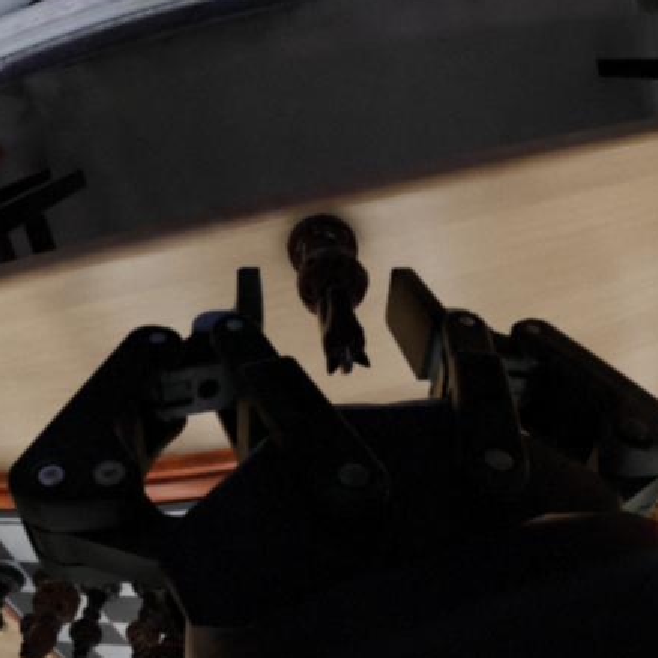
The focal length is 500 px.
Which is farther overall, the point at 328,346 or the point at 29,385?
the point at 29,385

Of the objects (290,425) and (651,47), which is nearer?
(290,425)

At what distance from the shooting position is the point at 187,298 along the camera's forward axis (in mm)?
222

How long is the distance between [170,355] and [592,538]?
9.0cm

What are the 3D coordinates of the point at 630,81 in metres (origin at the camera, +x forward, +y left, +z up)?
(1.139, -0.890, 0.639)

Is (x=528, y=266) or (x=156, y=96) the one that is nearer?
(x=528, y=266)

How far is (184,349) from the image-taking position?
4.62 inches

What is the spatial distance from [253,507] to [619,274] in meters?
0.247

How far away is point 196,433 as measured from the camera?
258 mm

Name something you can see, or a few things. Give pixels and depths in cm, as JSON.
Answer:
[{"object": "black pawn", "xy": [84, 633], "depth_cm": 24.3}]

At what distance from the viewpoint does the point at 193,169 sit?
3.674 ft

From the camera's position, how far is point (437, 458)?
3.50 inches

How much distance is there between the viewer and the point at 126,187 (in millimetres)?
1117

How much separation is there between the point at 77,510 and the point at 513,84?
132.4cm

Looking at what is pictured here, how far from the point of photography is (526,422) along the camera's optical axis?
0.132m

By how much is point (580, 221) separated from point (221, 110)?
1021 millimetres

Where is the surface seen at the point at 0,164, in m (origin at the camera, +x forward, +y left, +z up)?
(1.040, 0.834, 0.408)

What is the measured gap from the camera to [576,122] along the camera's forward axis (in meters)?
1.176
